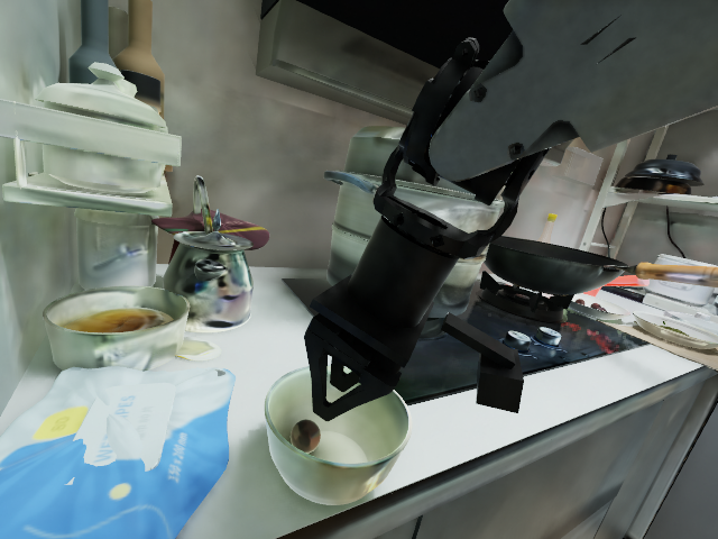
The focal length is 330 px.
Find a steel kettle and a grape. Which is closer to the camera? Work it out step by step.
Steel kettle: at (218, 276), depth: about 43.4 cm
Grape: at (306, 439), depth: about 27.5 cm
Depths: 27.5 < 43.4
Answer: grape
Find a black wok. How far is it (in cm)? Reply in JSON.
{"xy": [528, 266], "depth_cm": 70.1}
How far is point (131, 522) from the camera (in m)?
0.192
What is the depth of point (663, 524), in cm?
99.8
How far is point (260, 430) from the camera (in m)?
0.304
